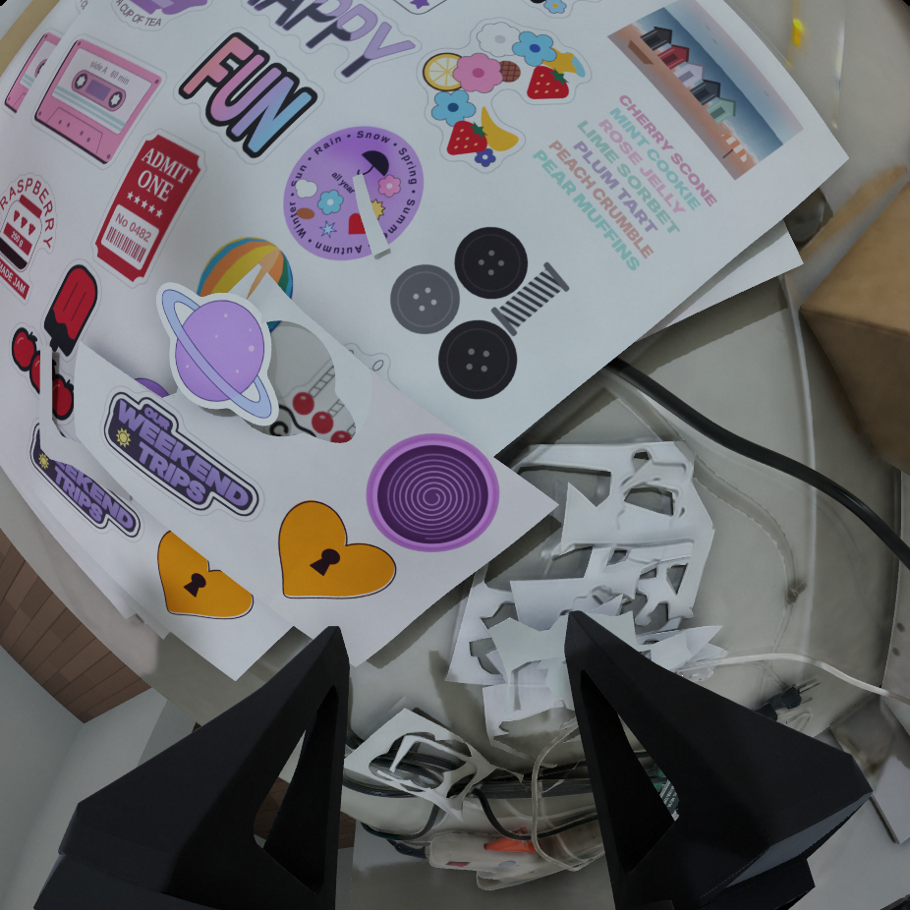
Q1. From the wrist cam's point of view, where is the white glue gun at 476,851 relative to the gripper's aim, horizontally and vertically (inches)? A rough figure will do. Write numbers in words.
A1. One inch right, then ten inches down

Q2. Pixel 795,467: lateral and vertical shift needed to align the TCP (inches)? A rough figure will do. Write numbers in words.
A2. Four inches right, then one inch up

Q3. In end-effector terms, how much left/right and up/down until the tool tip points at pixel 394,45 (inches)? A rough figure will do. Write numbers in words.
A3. One inch left, then six inches up

